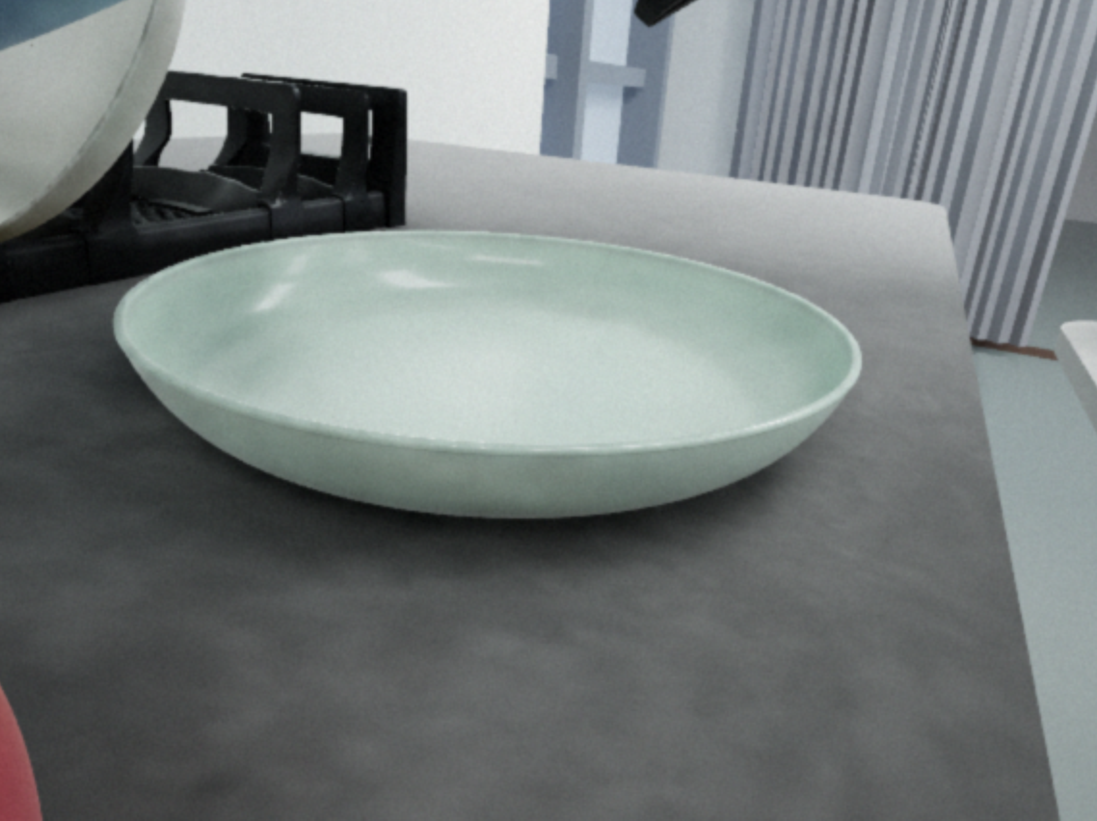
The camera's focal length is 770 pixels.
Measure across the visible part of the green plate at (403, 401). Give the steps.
Actual size ~ 16.9 cm
Edges: (138, 374), (859, 374)
Size in the image = 859 - 138 = 721 px
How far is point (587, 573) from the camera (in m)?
0.148
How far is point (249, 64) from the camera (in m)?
0.925
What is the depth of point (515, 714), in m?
0.114
